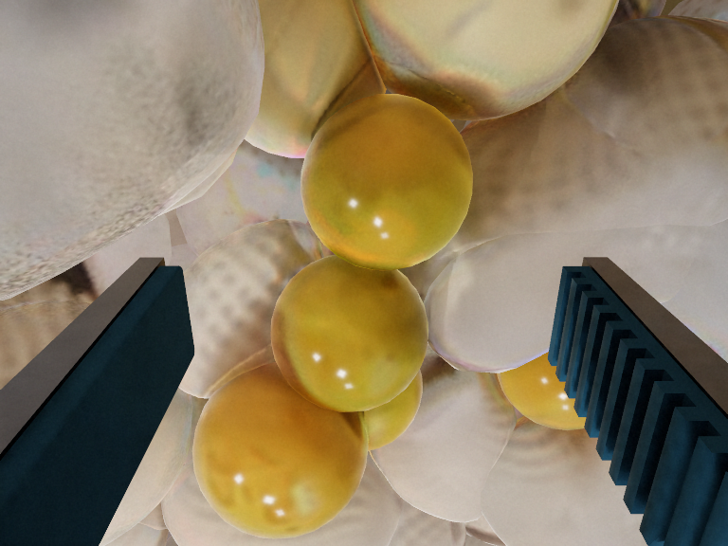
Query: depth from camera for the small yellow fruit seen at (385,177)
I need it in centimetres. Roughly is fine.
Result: Roughly 14 centimetres
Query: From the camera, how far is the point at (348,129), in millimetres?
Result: Roughly 142 millimetres
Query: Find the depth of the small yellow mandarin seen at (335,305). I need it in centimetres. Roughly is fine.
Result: Roughly 15 centimetres
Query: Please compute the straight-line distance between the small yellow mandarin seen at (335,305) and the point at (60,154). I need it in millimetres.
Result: Roughly 87 millimetres
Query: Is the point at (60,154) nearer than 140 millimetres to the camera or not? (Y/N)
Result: Y
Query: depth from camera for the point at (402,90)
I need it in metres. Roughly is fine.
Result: Roughly 0.16 metres
